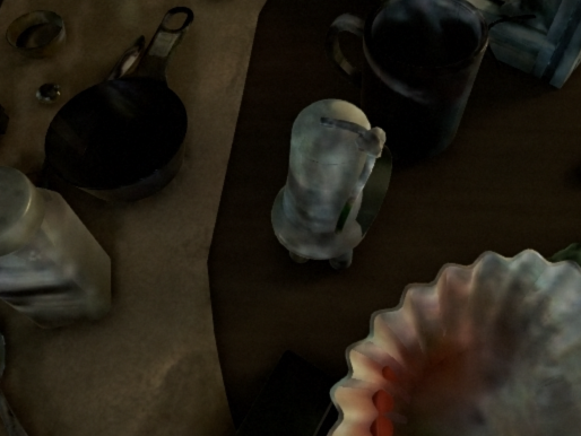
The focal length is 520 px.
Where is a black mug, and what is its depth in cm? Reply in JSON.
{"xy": [408, 28], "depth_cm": 33.8}
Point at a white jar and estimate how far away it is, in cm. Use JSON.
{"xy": [53, 261], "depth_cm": 24.7}
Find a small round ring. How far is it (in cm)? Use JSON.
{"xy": [48, 25], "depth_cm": 43.6}
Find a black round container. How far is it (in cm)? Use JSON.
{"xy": [126, 151], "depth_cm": 36.8}
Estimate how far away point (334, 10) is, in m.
0.442
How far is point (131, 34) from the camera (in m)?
0.434
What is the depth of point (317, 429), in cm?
26.1
